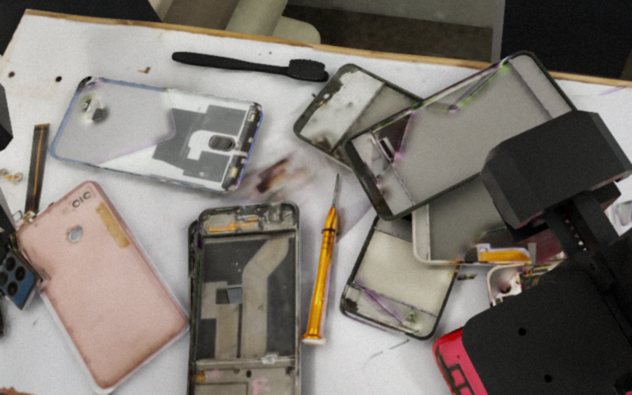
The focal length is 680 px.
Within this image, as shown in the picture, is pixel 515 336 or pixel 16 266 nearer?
pixel 515 336

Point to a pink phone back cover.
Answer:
[104,293]

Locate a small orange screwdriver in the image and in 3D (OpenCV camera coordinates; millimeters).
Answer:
(329, 232), at (10, 25, 481)

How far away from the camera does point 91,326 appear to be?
0.491m

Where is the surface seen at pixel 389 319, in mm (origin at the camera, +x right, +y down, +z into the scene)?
(49, 81, 451)

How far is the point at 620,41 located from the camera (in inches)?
29.19

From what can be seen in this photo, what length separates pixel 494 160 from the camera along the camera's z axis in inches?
12.74

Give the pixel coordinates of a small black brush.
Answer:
(307, 68)

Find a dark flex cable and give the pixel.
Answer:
(34, 169)

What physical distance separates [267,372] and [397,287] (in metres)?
0.104

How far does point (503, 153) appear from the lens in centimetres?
32.0

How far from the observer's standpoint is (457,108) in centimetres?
48.6

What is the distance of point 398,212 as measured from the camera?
18.06 inches

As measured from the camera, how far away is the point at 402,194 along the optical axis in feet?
1.521

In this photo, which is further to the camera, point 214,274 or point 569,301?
point 214,274

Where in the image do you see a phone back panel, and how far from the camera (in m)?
(183, 128), 0.539 m

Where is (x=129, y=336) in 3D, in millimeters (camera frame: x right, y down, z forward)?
(-132, 99, 482)

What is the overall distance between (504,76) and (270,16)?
1.126 m

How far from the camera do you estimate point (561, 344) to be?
0.875 feet

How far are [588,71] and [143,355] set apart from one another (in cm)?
60.5

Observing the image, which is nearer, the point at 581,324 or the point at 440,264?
the point at 581,324

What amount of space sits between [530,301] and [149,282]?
0.999 feet
